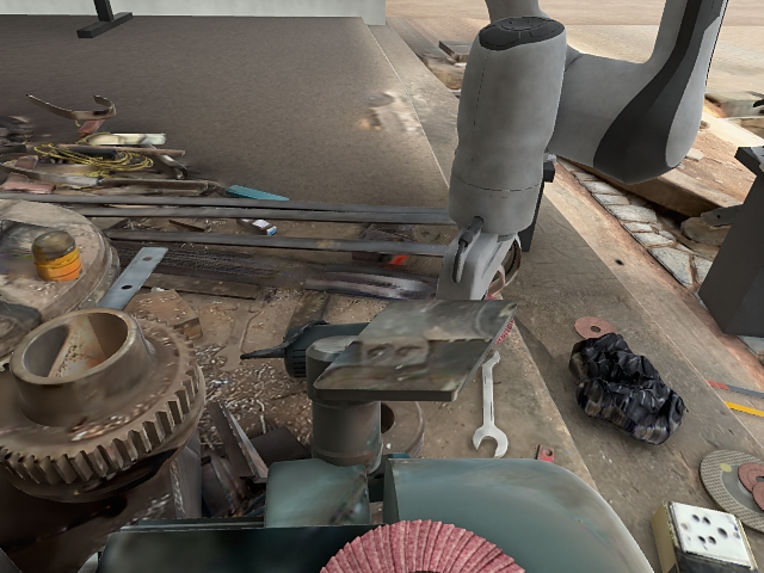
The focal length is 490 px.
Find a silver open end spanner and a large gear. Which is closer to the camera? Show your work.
Silver open end spanner: at (501, 442), depth ≈ 52.9 cm
Large gear: at (119, 395), depth ≈ 36.7 cm
Comparison: 36.7 < 52.9
Closer to the camera: large gear
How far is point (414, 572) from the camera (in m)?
0.193
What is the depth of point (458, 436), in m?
0.543
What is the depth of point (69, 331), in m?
0.401
